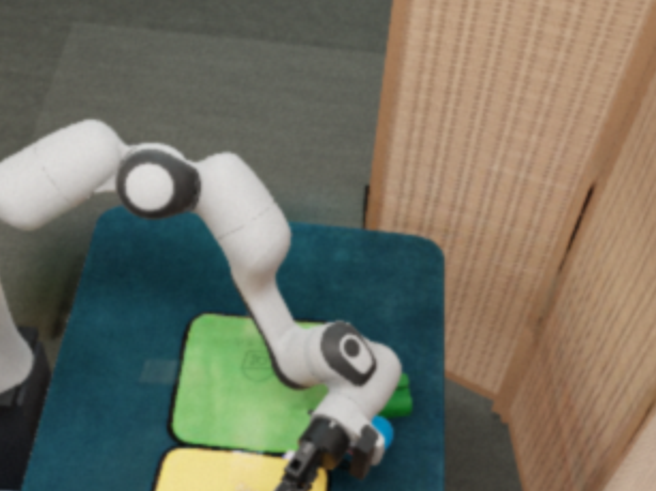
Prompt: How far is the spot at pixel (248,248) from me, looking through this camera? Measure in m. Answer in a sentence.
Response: Seen from the camera, the spot at pixel (248,248) lies at a depth of 1.56 meters.

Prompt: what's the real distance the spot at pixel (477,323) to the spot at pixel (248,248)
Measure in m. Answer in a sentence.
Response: The distance from the spot at pixel (477,323) to the spot at pixel (248,248) is 1.06 meters.

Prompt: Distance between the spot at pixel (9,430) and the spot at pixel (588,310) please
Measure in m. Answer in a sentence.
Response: The real-world distance between the spot at pixel (9,430) and the spot at pixel (588,310) is approximately 1.14 meters.

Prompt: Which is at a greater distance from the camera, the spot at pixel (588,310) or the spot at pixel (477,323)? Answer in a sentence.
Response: Depth comparison of the spot at pixel (588,310) and the spot at pixel (477,323): the farther is the spot at pixel (477,323).

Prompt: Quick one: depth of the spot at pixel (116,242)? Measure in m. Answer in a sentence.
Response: The spot at pixel (116,242) lies at roughly 2.04 meters from the camera.

